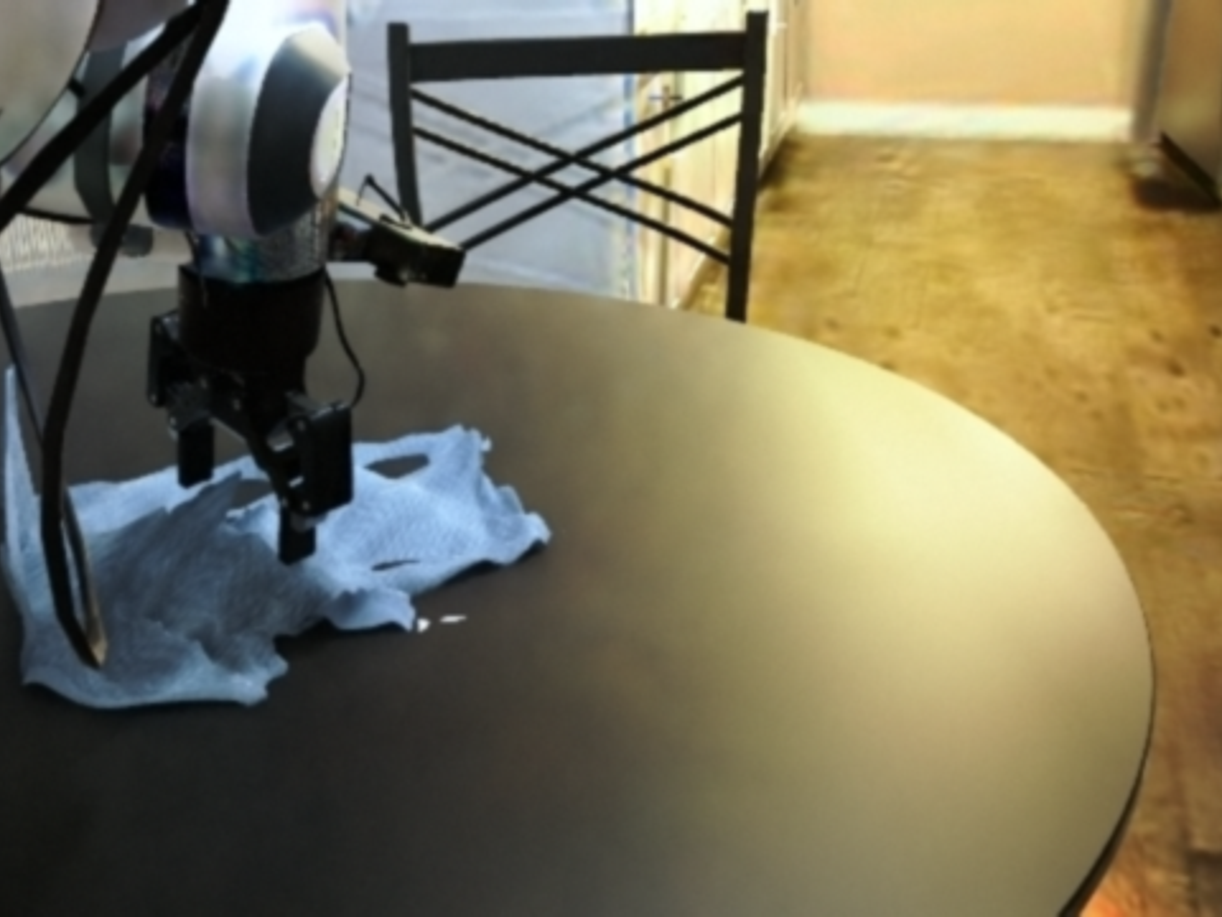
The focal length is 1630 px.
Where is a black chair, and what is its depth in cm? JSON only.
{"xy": [408, 59], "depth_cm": 191.9}
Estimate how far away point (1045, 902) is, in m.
0.661
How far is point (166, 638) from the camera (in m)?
0.856
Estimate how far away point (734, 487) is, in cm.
103.5
